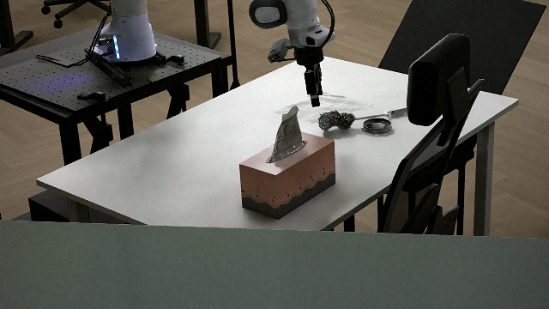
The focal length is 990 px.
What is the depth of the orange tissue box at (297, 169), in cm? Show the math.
Actual size ≈ 27.0 cm
Opposite edges: (242, 200), (334, 150)
Size in the image = √((334 − 242)² + (200 − 150)²) = 105 px
Depth = focal length × actual size / size in the image = 990 × 27.0 / 105 = 254.6 cm
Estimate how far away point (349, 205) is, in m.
2.423
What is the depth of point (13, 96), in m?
3.001
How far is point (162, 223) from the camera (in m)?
2.389
